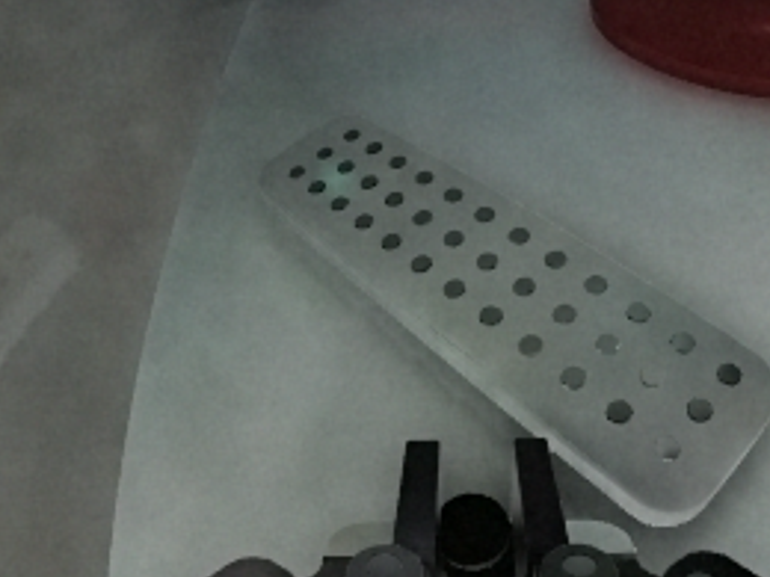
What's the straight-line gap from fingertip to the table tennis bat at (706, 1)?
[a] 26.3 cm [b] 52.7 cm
[a]
